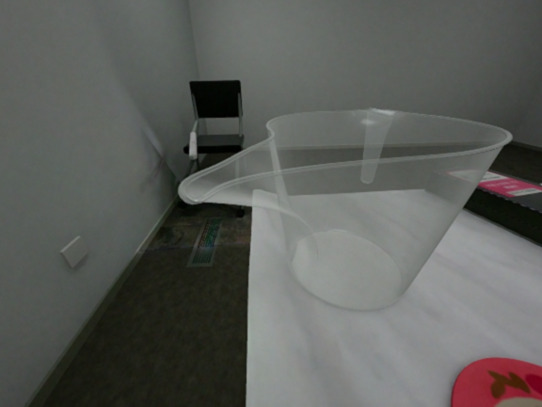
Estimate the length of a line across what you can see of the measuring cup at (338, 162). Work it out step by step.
True size ≈ 15.2 cm
Opposite edges: (274, 118), (444, 236)
Apparent size = √((444 - 274)² + (236 - 118)²) = 207 px
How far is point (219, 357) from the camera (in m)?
0.80
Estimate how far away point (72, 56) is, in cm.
85.1
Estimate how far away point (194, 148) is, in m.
1.01
